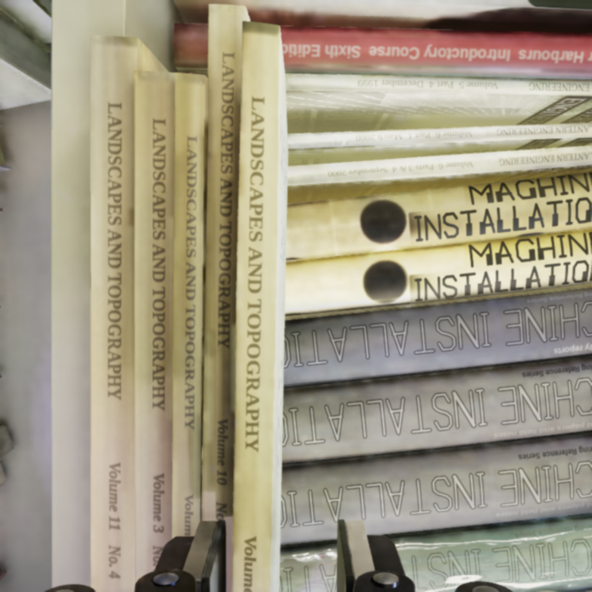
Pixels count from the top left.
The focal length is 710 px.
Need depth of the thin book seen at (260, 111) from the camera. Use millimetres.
159 mm
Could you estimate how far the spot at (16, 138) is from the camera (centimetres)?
53.2 cm
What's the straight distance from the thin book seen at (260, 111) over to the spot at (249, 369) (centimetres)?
5.8 cm
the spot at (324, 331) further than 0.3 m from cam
yes
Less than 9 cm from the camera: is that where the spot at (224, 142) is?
no
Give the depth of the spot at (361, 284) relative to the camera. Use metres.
0.371 m
